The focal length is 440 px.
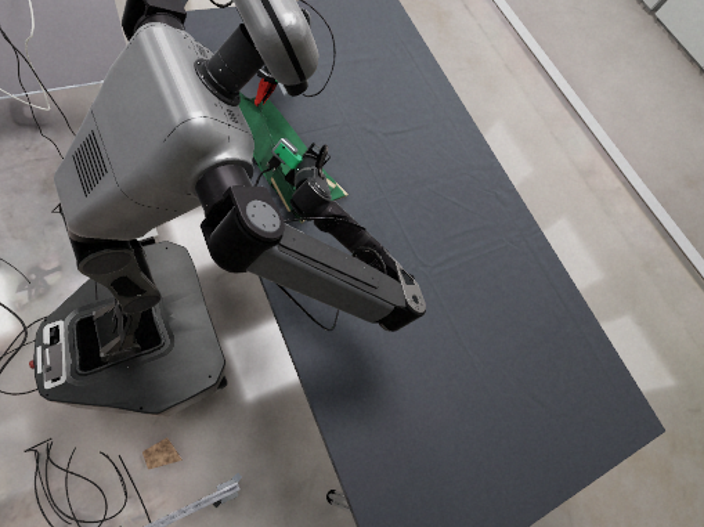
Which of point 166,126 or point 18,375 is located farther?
point 18,375

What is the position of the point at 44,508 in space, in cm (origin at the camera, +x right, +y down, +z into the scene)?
(-113.0, 90.0, 155.0)

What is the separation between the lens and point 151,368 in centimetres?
150.0

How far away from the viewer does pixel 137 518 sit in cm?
161.3

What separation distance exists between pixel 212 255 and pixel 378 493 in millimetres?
679

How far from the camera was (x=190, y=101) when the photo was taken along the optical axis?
2.127 ft

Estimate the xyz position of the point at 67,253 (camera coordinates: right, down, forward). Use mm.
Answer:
(-1295, -44, 1929)

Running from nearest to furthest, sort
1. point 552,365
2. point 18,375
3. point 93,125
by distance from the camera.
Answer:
1. point 93,125
2. point 552,365
3. point 18,375

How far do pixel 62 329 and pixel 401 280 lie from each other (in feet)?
4.20

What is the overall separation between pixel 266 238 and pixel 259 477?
1.46 metres

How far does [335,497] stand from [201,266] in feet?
3.80

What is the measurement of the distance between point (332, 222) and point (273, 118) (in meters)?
0.62

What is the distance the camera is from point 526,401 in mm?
1189

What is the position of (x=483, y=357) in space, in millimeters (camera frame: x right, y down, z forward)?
(348, 251, 1210)

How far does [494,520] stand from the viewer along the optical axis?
104.9 cm

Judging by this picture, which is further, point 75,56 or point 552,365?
point 75,56

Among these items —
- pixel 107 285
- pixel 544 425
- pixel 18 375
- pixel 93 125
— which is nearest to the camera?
pixel 93 125

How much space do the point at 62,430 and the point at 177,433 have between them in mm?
434

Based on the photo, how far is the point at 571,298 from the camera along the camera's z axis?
53.51 inches

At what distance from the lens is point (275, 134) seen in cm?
132.5

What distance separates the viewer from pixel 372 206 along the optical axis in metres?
1.32

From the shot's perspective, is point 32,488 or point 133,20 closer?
point 133,20

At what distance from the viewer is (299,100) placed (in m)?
1.41
